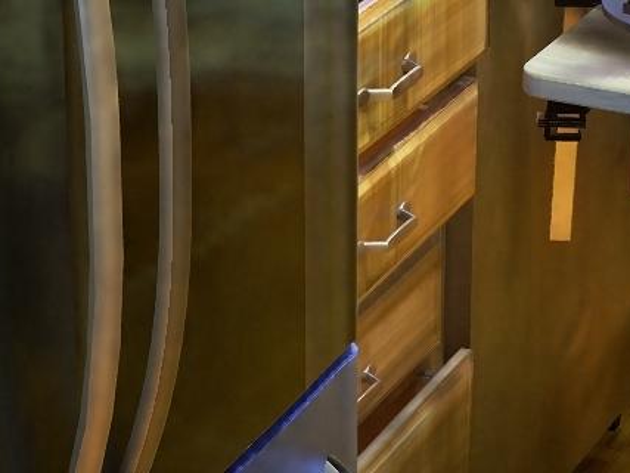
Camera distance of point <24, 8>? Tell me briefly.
Approximately 181 cm.
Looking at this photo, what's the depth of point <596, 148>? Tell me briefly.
Looks like 329 cm.
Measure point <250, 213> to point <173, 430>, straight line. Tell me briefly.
Around 17 cm, point to point.
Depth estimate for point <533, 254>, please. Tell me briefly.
317 cm.
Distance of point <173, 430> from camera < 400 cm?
yes
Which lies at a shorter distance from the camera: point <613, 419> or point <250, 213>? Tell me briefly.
Point <250, 213> is the nearer one.
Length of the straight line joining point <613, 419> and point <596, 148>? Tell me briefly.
That's roughly 38 cm.
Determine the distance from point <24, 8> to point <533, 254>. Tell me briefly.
approx 143 cm
